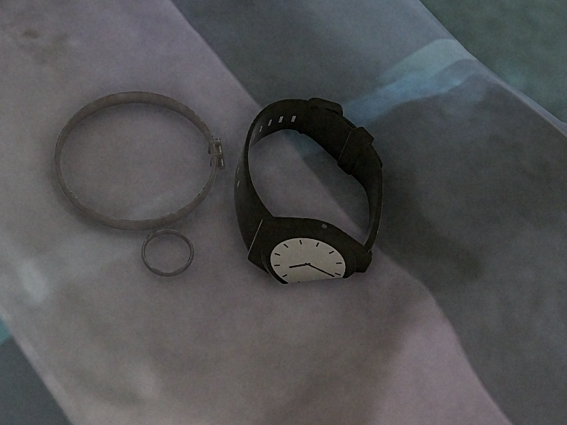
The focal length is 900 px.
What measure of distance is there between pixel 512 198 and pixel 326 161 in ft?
0.236

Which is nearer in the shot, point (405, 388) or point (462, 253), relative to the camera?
point (405, 388)

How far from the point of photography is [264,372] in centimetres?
29.3

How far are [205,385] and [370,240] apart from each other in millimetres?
74

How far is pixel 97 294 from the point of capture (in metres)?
0.308

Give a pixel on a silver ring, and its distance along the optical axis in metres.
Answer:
(151, 235), 0.319 metres

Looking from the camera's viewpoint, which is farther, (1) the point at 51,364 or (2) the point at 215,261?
(2) the point at 215,261

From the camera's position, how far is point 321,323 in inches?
11.90

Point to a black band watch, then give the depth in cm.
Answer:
(320,249), 30.1 cm

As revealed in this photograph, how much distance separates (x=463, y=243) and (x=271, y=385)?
87 mm

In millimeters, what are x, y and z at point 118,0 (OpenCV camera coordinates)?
(-69, -89, 377)

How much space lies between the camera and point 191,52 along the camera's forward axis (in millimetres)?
369

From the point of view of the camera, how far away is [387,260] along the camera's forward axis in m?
0.313

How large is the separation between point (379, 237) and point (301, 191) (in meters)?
0.036

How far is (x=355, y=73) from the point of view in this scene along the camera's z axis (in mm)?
376

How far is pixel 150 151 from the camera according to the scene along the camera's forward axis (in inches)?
13.46

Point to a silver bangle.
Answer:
(178, 216)

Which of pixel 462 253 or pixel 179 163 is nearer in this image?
pixel 462 253

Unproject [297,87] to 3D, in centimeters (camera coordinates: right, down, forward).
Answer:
(0.6, -5.1, 36.6)

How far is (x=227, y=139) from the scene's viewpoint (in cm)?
34.7
